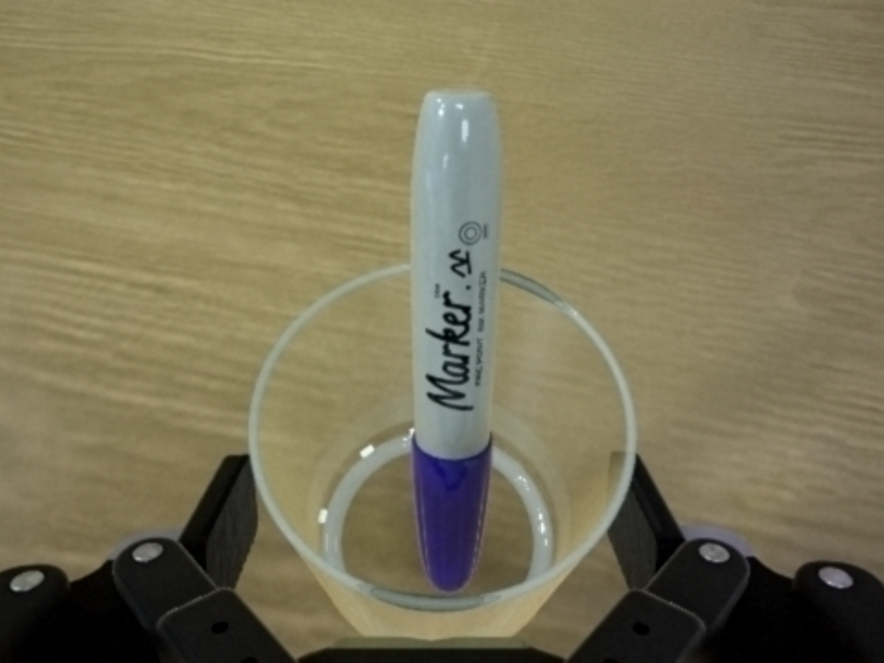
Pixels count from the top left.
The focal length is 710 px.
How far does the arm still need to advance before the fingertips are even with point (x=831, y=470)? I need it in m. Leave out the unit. 0.045
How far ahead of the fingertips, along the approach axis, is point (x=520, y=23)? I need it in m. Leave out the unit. 0.259
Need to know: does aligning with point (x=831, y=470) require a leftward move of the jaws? no
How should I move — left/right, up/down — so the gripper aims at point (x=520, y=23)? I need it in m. 0.048 to the right, 0.124 up
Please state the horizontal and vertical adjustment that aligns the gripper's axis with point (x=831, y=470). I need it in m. 0.133 to the right, 0.030 down
